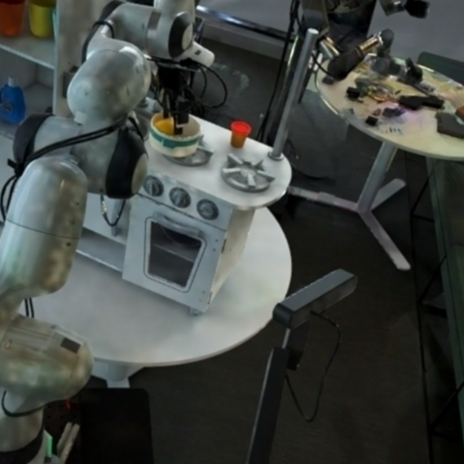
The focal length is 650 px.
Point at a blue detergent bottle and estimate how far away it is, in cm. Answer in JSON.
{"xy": [8, 96], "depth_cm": 166.8}
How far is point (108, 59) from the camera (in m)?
1.050
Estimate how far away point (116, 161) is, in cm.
100.4
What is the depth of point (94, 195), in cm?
167.6
